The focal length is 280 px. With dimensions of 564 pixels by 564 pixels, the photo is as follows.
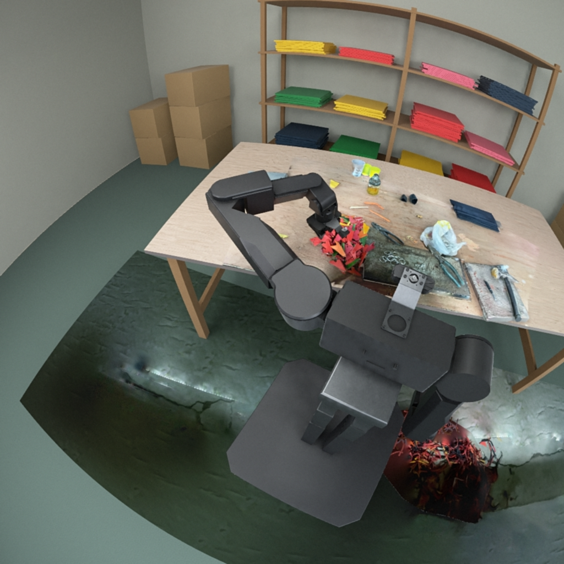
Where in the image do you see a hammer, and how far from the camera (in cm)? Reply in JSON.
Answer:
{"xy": [506, 279], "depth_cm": 89.4}

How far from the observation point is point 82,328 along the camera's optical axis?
1598 mm

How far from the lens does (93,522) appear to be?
833 mm

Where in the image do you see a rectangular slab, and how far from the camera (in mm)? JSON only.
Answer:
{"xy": [476, 278], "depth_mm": 929}

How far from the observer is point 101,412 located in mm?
1249

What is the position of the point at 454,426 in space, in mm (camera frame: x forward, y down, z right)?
(1194, 775, 930)

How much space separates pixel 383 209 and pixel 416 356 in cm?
92.0

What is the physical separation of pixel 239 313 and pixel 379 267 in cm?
100.6

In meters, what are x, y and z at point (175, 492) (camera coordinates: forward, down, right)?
(1.028, 1.003, -0.506)

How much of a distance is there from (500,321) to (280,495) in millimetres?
1052

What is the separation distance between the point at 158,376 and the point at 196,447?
461 mm

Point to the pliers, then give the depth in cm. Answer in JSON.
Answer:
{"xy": [448, 264], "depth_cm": 96.2}

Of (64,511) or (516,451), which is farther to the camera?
(516,451)

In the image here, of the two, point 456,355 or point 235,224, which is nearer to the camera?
point 456,355

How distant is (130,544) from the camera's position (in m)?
0.802

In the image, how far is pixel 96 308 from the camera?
1714 millimetres

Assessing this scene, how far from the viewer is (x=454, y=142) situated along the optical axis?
1849mm

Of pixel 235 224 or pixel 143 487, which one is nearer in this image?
pixel 235 224

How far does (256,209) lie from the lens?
2.533 ft

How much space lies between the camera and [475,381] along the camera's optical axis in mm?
443
